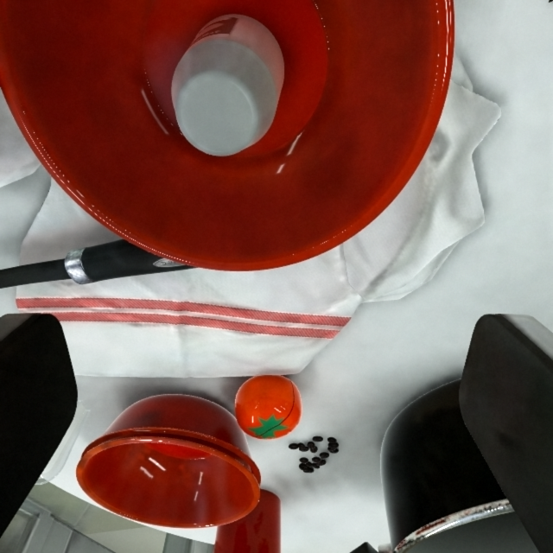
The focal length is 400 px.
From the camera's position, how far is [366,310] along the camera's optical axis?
303 millimetres

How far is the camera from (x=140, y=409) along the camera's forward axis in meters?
0.344

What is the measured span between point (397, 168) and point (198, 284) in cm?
16.5

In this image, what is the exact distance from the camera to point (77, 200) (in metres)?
0.173

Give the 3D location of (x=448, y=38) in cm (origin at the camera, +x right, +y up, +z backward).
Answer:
(5.7, 7.9, -13.2)

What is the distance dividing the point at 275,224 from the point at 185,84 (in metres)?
0.088

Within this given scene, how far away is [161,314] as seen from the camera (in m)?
0.298

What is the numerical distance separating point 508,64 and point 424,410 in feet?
0.881

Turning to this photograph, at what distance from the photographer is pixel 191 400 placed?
1.165 feet

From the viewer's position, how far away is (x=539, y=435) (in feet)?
0.161

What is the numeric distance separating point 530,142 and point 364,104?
109 millimetres

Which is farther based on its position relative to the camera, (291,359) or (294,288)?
(291,359)

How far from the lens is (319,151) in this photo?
0.660 feet

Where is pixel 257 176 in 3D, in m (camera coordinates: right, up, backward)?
(-0.010, 0.054, -0.213)

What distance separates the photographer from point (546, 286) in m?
0.285

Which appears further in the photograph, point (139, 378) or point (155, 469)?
point (155, 469)

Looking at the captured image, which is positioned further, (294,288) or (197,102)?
(294,288)
